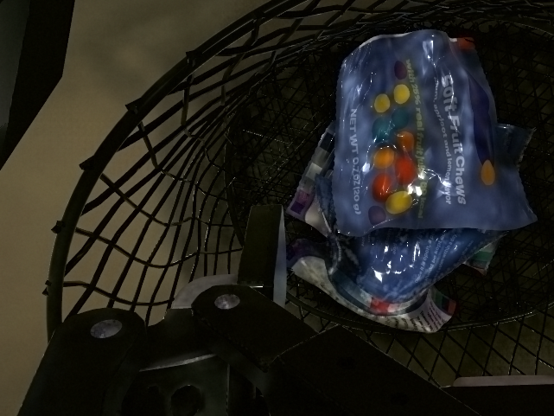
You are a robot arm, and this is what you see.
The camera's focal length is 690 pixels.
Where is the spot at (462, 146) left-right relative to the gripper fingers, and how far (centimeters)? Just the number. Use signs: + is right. 1.0
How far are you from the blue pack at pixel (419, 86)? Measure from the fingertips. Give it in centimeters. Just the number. 5.8
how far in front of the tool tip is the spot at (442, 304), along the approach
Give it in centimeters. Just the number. 6.9
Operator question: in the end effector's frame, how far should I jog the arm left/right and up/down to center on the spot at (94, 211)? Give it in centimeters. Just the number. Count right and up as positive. (-12.0, -3.9)
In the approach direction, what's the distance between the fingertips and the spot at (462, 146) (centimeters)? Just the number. 4.7
